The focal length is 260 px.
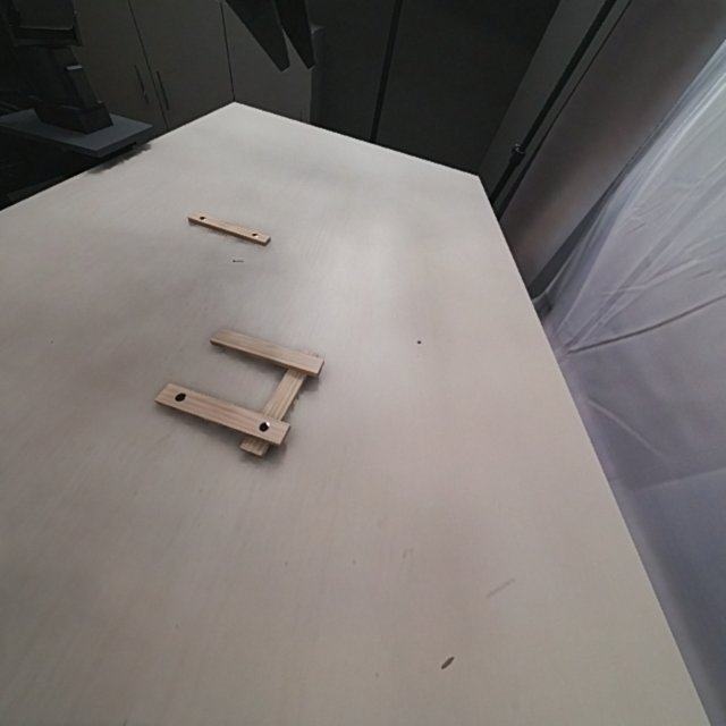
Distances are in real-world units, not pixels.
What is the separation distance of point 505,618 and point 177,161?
71.8cm

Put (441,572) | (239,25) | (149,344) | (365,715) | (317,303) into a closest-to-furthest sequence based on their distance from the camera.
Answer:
(365,715) < (441,572) < (149,344) < (317,303) < (239,25)

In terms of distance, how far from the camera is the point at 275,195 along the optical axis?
44.8 cm

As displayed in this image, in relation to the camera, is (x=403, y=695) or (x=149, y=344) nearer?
(x=403, y=695)

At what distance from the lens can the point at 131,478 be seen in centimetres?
18.0

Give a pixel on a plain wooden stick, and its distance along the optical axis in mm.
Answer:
[228,338], 253 mm

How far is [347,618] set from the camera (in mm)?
162

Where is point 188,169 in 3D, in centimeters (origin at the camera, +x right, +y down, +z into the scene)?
(-29.4, -32.6, 43.9)

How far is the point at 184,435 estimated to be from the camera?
203 millimetres

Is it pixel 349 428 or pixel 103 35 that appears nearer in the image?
pixel 349 428

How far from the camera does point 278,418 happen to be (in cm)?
21.8

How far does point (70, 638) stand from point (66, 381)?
6.67 inches

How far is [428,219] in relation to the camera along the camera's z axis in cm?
52.0

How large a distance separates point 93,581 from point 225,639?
8.3 cm

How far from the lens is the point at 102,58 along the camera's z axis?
1280 millimetres

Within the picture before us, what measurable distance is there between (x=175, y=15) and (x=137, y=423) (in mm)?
1990

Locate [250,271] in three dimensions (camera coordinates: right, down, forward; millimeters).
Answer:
(-141, -114, 325)

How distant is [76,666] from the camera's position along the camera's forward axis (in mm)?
132
